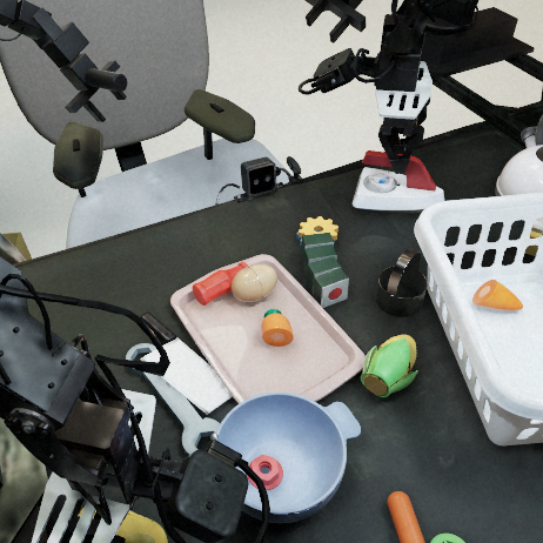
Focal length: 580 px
From the viewpoint of this photo, the sushi slice at pixel (327,290) is 0.69 m away.
Between the spot at pixel (17,313) and the white basket at pixel (515,368), the nearer to the camera turns out to be the spot at pixel (17,313).
Of the spot at pixel (252,199) and the spot at pixel (73,309), the one in front from the camera's view is the spot at pixel (73,309).
The spot at pixel (320,274) and the spot at pixel (268,167) differ in depth, and the closer of them is the spot at pixel (320,274).
A straight line from the white basket at pixel (515,368) to the spot at pixel (17,313) would be 0.52 m long.
The sushi slice at pixel (327,290) lies at a distance from the spot at pixel (268,167) of about 0.24 m.
Between the spot at pixel (307,245) and the spot at pixel (31,98), the object deeper in the scene is the spot at pixel (31,98).
